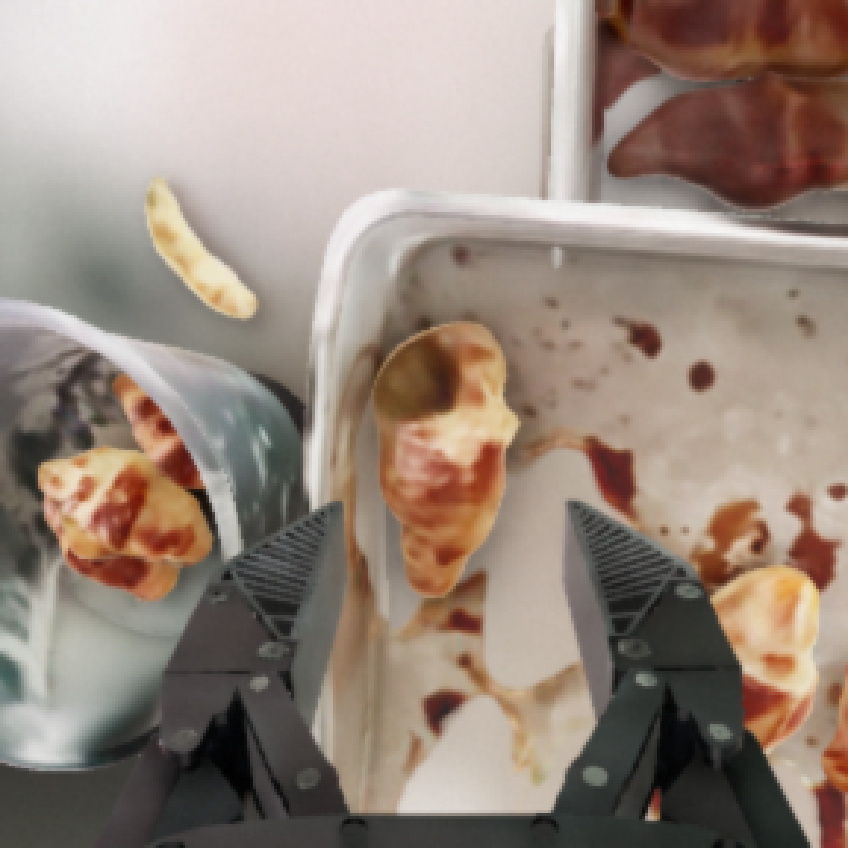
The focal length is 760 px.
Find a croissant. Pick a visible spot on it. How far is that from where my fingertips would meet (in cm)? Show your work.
Where the fingertips would meet: pixel (455, 531), depth: about 22.3 cm
Croissant: pixel (451, 375), depth: about 24.5 cm
Ahead = object depth - fingertip depth = 24.5 - 22.3 = 2.2 cm
Right of the fingertips: about -0.1 cm
Down from the fingertips: about -4.7 cm
Total distance = sqrt(ahead^2 + right^2 + down^2) = sqrt(2.2^2 + (-0.1)^2 + (-4.7)^2) = 5.2 cm
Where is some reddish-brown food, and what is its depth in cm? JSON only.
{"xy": [825, 128], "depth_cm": 27.0}
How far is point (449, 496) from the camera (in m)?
0.248
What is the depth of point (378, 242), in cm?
23.7
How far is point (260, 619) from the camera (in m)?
0.163
